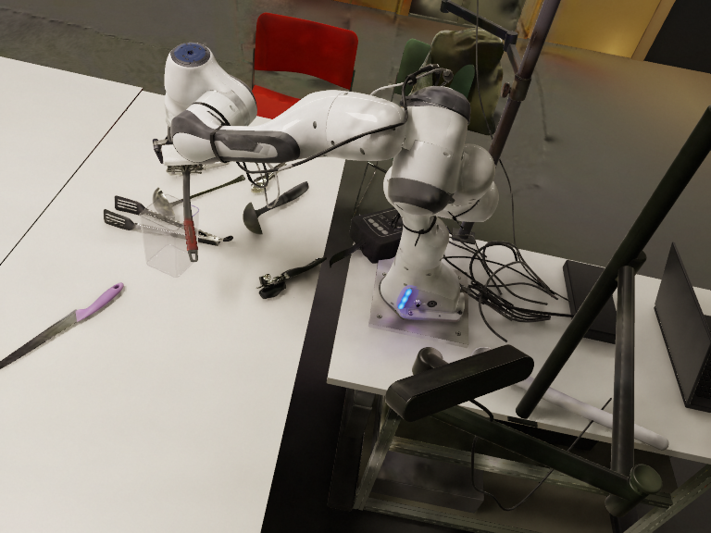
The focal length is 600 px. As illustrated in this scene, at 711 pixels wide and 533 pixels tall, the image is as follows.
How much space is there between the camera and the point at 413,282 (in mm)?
1450

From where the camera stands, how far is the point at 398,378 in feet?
4.55

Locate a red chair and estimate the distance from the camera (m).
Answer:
(297, 39), 2.733 m

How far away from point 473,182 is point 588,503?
4.781 feet

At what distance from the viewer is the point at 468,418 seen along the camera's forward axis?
0.71 metres

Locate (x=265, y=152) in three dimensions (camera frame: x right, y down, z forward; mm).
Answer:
(-151, -191, 995)

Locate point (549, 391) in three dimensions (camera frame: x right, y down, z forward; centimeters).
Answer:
(45.1, 29.2, 138.5)

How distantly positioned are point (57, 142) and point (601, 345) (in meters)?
1.68

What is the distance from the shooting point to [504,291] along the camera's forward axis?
1657mm

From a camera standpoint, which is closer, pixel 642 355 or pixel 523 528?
pixel 642 355

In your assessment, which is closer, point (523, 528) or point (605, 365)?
point (605, 365)

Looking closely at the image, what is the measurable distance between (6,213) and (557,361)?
4.615ft

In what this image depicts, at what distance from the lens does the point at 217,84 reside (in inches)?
42.00

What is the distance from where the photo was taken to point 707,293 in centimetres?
180.4

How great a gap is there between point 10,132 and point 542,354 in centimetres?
166.7

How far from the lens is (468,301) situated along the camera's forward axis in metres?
1.60

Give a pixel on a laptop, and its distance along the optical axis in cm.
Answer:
[684,328], 146.5 cm

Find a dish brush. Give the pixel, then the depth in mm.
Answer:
(193, 241), 1324 mm

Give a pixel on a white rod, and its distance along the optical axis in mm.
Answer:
(592,412), 1357 mm

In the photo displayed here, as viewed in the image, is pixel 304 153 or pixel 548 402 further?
pixel 548 402

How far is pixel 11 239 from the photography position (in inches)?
58.95
